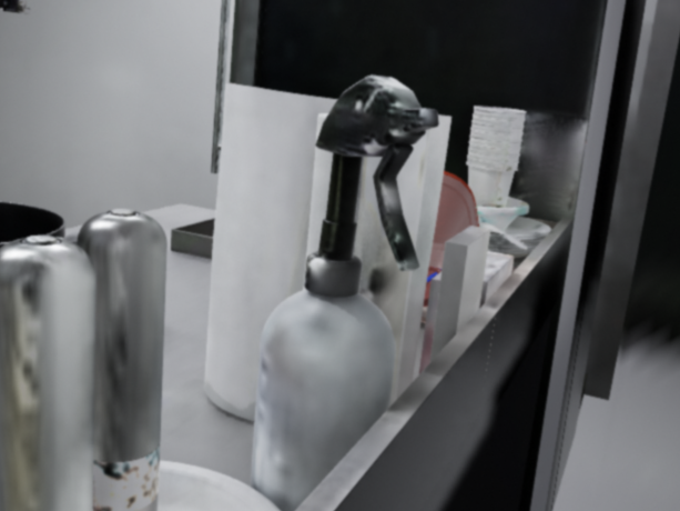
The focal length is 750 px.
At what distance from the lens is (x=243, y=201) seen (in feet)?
2.147

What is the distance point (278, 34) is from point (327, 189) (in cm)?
103.1

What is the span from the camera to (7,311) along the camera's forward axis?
34.4 cm

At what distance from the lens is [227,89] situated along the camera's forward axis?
2.199 feet

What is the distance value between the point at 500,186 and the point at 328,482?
0.884 meters

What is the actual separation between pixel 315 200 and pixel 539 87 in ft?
2.874

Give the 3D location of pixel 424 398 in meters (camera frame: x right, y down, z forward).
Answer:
(0.058, 0.098, 0.516)

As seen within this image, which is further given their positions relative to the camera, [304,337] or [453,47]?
[453,47]

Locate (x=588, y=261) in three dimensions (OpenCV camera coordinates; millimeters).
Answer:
(627, 15, 1893)

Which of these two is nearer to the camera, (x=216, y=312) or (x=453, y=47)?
(x=216, y=312)

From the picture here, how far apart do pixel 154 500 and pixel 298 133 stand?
1.013 ft

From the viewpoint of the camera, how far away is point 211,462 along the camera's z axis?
0.602 metres

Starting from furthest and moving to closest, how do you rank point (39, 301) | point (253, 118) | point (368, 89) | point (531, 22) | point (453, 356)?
point (531, 22)
point (253, 118)
point (453, 356)
point (368, 89)
point (39, 301)

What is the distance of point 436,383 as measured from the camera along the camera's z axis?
0.543 m

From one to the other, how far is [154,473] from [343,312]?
15.7 centimetres

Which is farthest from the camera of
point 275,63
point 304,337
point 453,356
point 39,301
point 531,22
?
point 275,63

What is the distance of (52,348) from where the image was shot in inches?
13.86

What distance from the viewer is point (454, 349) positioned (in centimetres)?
61.5

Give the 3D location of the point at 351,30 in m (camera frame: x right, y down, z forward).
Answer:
(0.021, -0.433, 1.451)

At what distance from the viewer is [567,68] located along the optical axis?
1308 mm

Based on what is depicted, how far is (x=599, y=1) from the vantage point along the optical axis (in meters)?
1.267

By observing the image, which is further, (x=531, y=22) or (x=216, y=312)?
(x=531, y=22)

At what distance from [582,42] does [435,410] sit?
0.948m
